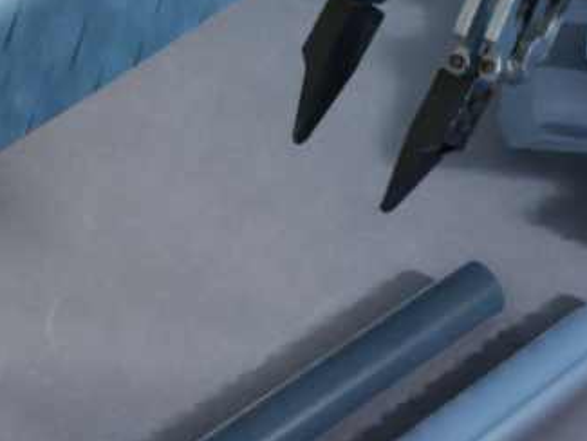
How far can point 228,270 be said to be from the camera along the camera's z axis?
91.1 cm

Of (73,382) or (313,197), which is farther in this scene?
(313,197)

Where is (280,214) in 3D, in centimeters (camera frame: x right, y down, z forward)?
(-0.6, -0.3, 93.6)

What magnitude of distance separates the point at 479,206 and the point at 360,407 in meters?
0.143

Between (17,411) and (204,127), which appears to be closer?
(17,411)

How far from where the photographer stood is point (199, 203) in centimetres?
94.3

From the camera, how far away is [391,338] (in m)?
0.841

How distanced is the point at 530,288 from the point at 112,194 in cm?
20.1

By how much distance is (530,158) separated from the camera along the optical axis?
95.8 centimetres

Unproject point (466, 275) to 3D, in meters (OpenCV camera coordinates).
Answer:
(0.075, 0.024, 0.866)

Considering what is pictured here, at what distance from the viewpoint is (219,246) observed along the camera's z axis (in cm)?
92.2

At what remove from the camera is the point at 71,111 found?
3.257 feet

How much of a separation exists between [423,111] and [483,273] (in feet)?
0.488

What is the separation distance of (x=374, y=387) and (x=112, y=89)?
0.247m

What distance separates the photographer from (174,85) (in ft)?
3.294

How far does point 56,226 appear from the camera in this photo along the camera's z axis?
0.935 meters

